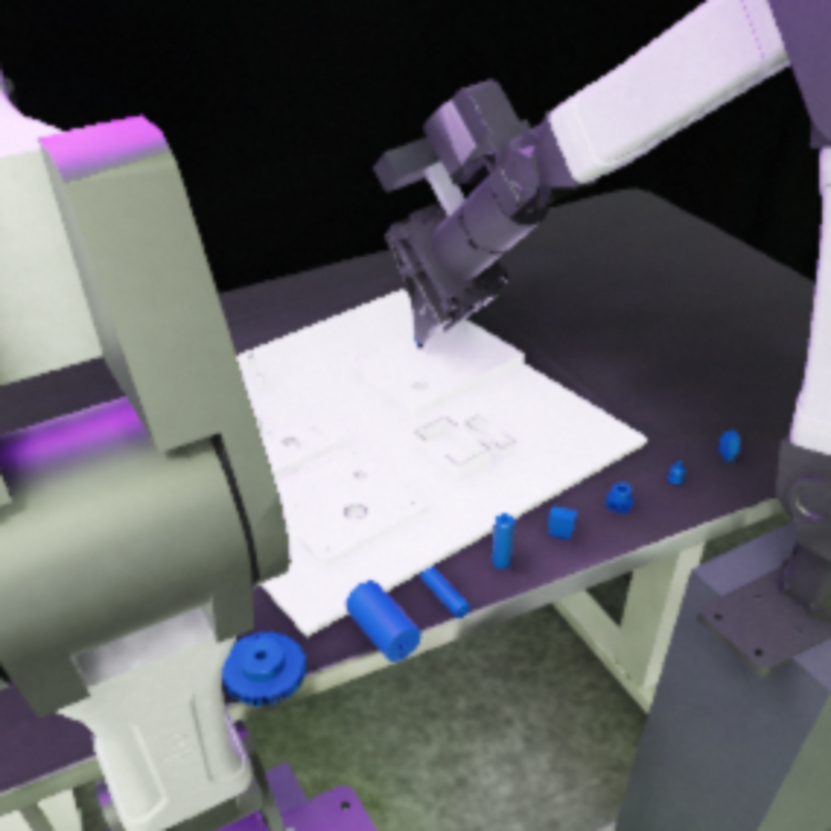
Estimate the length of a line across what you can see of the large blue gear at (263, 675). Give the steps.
Actual size ~ 5.4 cm
Endpoints: (263, 633), (263, 704)
Size in the image = 704 - 633 = 71 px
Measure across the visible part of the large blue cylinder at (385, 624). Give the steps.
Actual size ~ 6.6 cm
Endpoints: (354, 589), (410, 652)
Size in the image = sqrt((410 - 354)**2 + (652 - 589)**2) = 84 px
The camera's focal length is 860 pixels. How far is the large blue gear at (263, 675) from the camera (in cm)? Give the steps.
Depth = focal length * actual size / size in the image = 860 * 5.4 / 71 = 65.4 cm
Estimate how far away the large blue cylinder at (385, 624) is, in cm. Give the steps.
Depth = focal length * actual size / size in the image = 860 * 6.6 / 84 = 67.6 cm
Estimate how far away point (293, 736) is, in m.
1.505
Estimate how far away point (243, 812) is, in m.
0.450
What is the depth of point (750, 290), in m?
1.020
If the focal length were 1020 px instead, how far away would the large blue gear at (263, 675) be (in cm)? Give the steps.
Depth = focal length * actual size / size in the image = 1020 * 5.4 / 71 = 77.6 cm
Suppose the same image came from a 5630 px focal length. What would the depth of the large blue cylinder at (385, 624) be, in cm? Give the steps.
Depth = focal length * actual size / size in the image = 5630 * 6.6 / 84 = 442.4 cm
